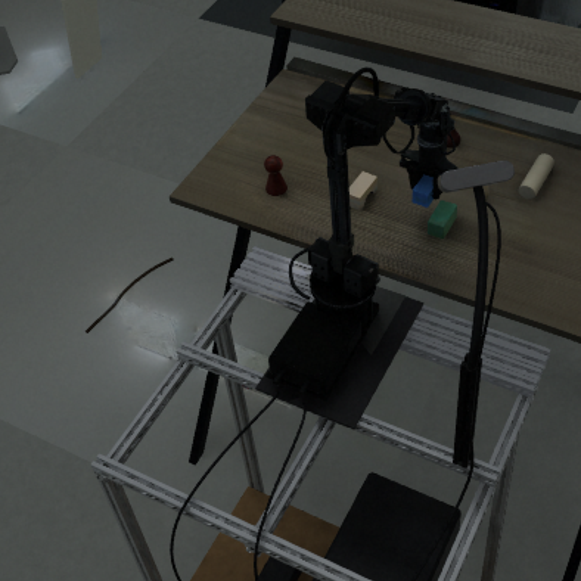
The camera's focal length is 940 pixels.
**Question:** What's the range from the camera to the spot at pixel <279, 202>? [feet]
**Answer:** 5.3ft.

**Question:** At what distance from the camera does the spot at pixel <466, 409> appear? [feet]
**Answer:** 3.8ft.

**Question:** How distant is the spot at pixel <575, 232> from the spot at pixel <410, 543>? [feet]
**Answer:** 1.8ft.

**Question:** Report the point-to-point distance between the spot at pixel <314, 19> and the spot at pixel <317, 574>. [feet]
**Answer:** 3.3ft.

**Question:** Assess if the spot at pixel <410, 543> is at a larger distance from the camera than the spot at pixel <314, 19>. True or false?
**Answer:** False.

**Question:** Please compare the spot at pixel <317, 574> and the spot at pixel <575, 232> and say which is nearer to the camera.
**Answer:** The spot at pixel <317, 574>.

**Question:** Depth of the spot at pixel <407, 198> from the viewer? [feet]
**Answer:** 5.2ft.

